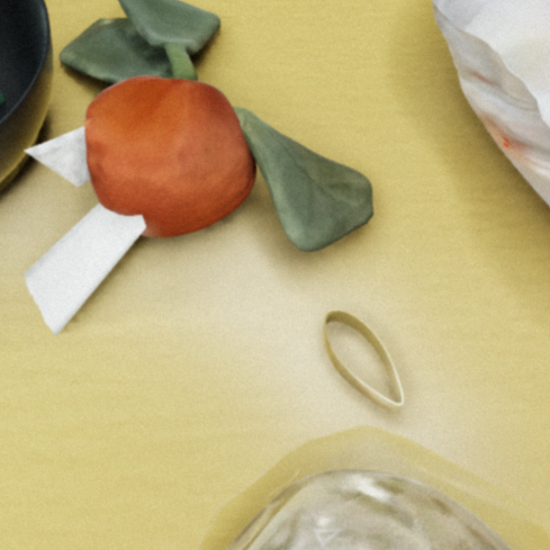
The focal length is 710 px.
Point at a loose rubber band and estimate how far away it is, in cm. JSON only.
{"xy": [361, 387], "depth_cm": 31.2}
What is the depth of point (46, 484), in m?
0.292
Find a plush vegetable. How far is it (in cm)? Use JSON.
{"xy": [186, 167], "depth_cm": 30.6}
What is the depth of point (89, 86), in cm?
40.4
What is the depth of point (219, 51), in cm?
42.3
